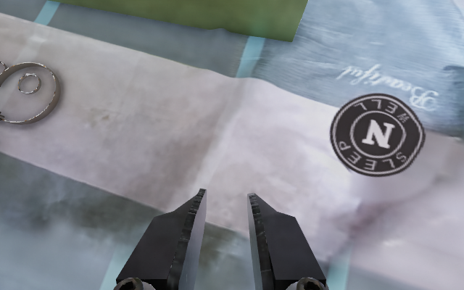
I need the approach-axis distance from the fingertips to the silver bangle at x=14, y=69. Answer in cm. The silver bangle at x=14, y=69: 12.5 centimetres.
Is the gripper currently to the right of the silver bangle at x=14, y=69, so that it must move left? yes
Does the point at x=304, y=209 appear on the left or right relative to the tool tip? Should be right.
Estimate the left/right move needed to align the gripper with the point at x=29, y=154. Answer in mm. About 171 millimetres to the left.
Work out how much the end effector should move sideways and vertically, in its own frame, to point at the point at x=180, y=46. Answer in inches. The gripper should go 1.9 inches to the left and 3.6 inches up.
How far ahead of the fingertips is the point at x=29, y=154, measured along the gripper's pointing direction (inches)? That'd be 3.6 inches.
